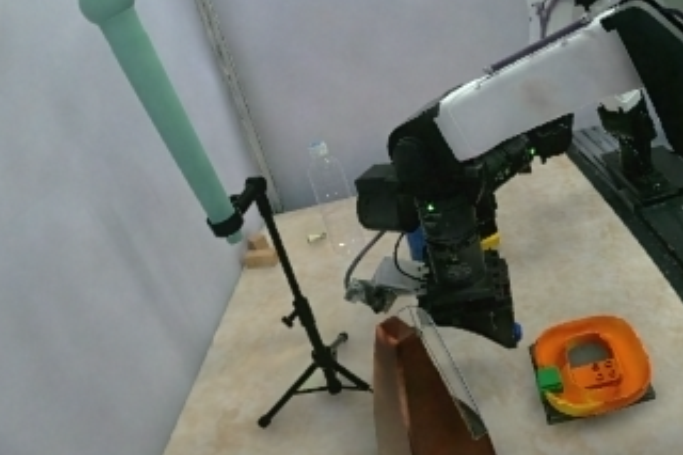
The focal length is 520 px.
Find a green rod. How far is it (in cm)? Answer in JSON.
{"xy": [133, 41], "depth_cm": 39.0}
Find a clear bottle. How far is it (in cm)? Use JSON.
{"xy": [336, 212], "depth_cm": 91.9}
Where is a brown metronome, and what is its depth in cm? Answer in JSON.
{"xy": [432, 424], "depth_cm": 42.0}
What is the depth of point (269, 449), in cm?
59.3
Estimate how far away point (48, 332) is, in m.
0.502
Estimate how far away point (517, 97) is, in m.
0.375
